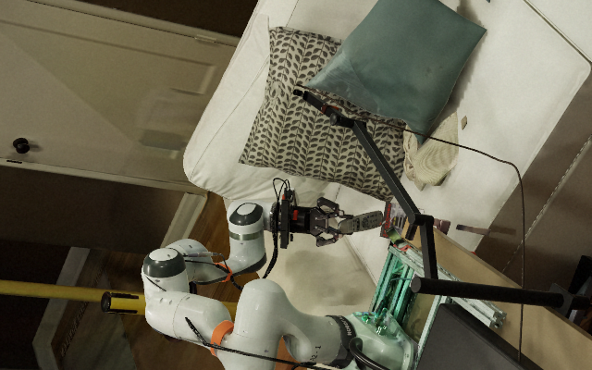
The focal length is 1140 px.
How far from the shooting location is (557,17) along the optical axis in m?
2.829

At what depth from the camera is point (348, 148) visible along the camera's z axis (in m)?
3.206

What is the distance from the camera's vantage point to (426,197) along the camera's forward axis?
313.7 centimetres

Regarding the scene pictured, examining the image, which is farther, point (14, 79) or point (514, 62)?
point (14, 79)

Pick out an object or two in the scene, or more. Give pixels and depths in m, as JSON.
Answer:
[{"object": "belt post", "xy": [127, 305], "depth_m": 3.565}, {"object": "blue pillow", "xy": [392, 64], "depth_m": 2.993}, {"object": "grey remote", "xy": [367, 218], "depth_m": 3.143}]

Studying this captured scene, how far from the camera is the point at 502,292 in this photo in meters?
2.283

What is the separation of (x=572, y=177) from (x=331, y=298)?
0.784m

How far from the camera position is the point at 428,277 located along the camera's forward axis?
2196 millimetres

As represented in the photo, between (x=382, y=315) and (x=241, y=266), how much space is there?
22.50 inches

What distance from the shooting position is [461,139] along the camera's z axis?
3039mm

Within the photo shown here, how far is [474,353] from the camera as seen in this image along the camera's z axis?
2449mm

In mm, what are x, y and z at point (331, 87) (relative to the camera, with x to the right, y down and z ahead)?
(96, -262, 3060)

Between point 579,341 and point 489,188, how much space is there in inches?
28.21

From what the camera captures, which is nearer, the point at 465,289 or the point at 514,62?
the point at 465,289

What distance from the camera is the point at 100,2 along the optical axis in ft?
14.701

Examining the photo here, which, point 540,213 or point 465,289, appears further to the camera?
point 540,213

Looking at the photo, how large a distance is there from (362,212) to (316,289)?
284 mm

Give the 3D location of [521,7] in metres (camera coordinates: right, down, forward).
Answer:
(0.583, -0.459, 2.947)
